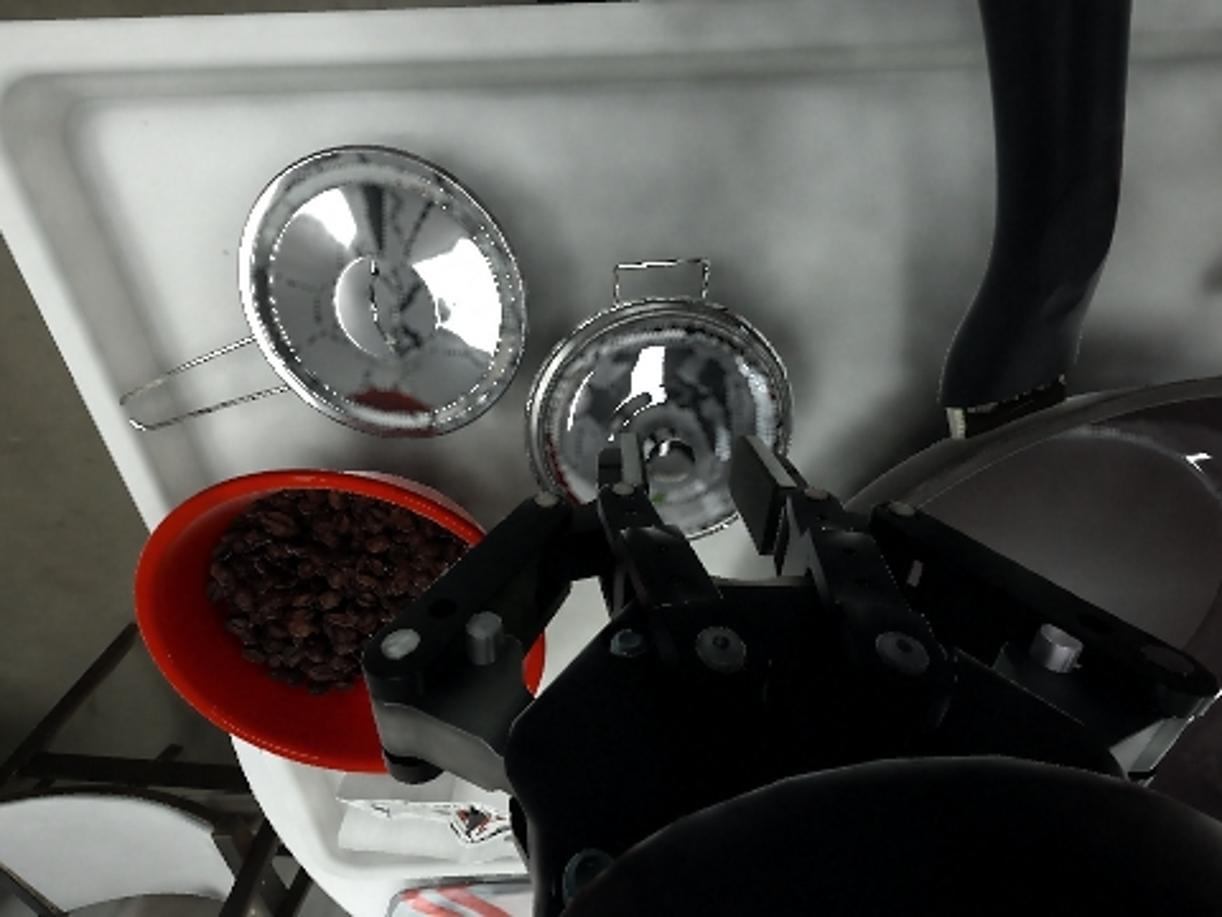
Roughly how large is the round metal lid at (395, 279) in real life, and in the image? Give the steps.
True size ~ 9.7 cm
Opposite edges: (289, 386), (477, 198)
Apparent size = sqrt((477 - 289)**2 + (386 - 198)**2) = 266 px
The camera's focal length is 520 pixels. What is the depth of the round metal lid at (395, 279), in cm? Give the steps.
Distance from the camera = focal length * true size / apparent size = 520 * 9.7 / 266 = 19.0 cm
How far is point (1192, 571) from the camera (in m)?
0.27
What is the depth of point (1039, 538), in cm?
25.6
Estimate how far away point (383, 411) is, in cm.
20.0
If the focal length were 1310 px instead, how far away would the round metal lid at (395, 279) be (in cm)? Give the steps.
Distance from the camera = focal length * true size / apparent size = 1310 * 9.7 / 266 = 47.8 cm
